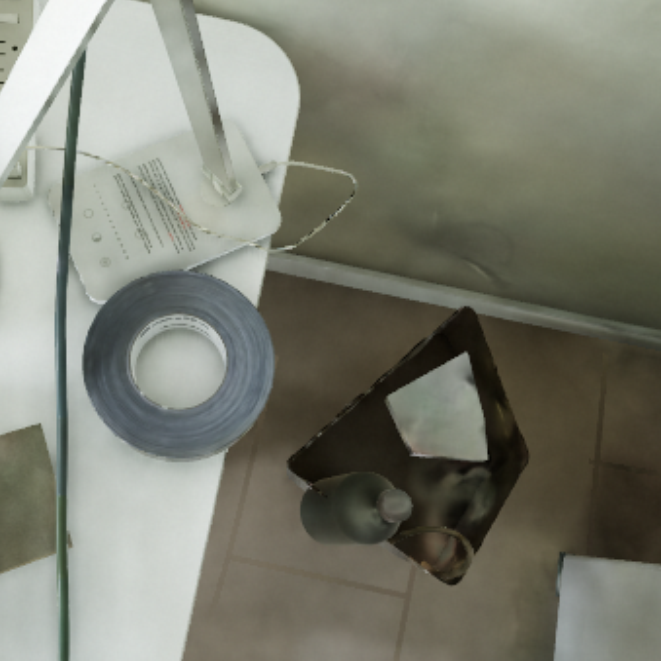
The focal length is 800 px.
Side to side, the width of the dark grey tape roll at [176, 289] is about 0.155 m.
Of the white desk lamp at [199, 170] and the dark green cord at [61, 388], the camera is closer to the dark green cord.
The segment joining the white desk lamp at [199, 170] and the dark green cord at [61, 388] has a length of 0.236 m.
